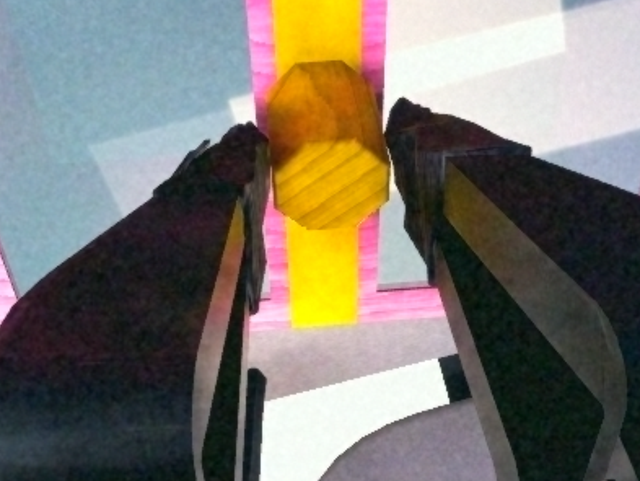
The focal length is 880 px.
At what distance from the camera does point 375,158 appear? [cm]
~13.0 centimeters
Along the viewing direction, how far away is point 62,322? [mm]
~83 millimeters
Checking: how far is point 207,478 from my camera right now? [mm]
~110 millimeters
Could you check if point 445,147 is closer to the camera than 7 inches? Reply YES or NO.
YES
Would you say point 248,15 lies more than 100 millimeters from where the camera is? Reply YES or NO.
YES
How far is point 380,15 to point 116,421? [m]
~0.086 meters
